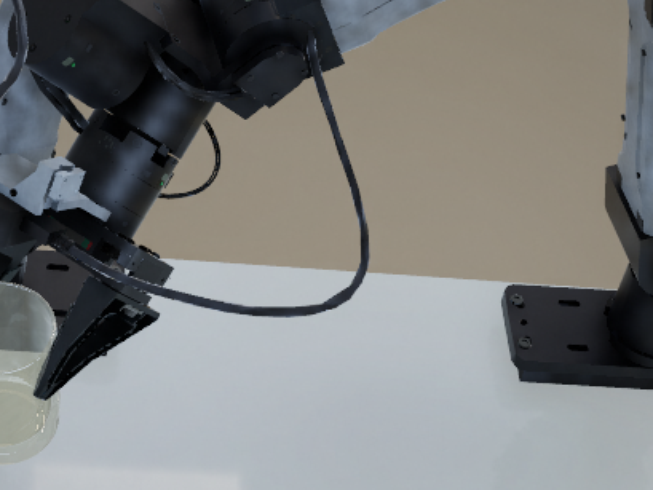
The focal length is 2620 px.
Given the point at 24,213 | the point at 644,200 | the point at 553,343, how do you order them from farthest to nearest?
1. the point at 553,343
2. the point at 644,200
3. the point at 24,213

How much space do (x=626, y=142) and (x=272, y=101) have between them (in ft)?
0.95

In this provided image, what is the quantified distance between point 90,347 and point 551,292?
421 mm

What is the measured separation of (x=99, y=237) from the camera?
144.6cm

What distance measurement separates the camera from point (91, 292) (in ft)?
4.73

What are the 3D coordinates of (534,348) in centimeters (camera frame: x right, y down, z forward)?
(13.9, 6.9, 175.2)

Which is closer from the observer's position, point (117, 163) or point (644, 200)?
point (117, 163)

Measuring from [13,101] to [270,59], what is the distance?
0.664 feet

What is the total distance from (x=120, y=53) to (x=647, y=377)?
1.676 ft

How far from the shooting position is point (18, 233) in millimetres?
1409

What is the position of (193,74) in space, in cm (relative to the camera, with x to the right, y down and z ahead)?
(-7.4, -9.6, 146.4)

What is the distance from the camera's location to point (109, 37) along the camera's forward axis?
4.655ft

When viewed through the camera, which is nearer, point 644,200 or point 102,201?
point 102,201

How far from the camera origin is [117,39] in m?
1.42

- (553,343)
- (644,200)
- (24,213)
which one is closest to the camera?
(24,213)

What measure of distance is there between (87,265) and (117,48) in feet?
0.40

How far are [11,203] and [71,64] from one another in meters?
0.08

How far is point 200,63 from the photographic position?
1.44m

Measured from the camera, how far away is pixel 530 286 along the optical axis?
5.879 feet

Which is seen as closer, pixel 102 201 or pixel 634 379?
pixel 102 201

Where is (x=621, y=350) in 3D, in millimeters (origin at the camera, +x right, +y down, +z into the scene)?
(198, 71, 1761)

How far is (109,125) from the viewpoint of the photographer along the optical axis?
1.47 meters

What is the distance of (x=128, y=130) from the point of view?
1473 mm
